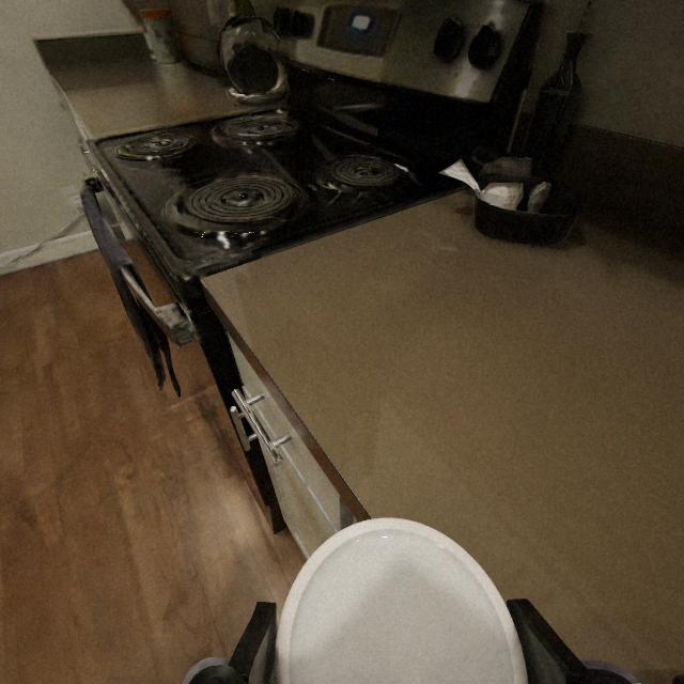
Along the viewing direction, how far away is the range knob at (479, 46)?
57.6 centimetres.

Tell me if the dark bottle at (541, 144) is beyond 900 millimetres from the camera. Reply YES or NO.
NO.

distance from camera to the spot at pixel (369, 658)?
11.9 centimetres.

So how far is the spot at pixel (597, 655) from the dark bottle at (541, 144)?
67.7 centimetres.

